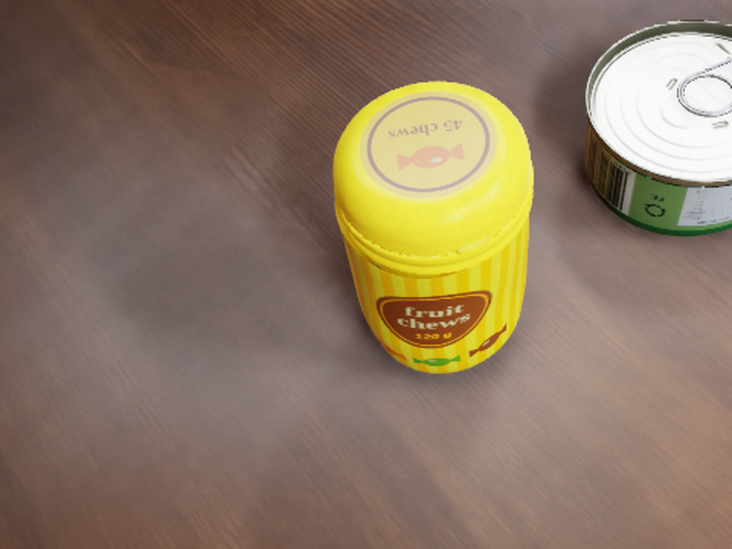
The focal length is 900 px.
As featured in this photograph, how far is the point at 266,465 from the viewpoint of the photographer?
0.30 m

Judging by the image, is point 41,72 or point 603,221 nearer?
point 603,221

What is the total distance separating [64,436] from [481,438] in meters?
0.15

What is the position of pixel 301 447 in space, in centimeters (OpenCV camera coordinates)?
(-2.2, 5.9, 30.6)

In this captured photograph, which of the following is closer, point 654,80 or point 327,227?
point 654,80

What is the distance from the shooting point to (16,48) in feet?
1.43

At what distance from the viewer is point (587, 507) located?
28.2cm

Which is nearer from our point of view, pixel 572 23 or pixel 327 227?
pixel 327 227

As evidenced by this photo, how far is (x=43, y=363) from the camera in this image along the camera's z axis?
33.8 cm

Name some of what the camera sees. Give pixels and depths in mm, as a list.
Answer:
- yellow container (403,212): 233 mm

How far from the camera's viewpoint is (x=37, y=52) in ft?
1.42

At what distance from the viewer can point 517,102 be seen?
37.3cm

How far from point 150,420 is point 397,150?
14.3 cm

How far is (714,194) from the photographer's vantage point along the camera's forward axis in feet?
0.99

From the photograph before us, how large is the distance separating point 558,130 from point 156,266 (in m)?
0.17

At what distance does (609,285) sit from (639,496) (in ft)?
0.25

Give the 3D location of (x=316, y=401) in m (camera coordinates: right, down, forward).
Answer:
(-0.017, 0.044, 0.314)

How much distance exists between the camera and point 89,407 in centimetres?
32.5
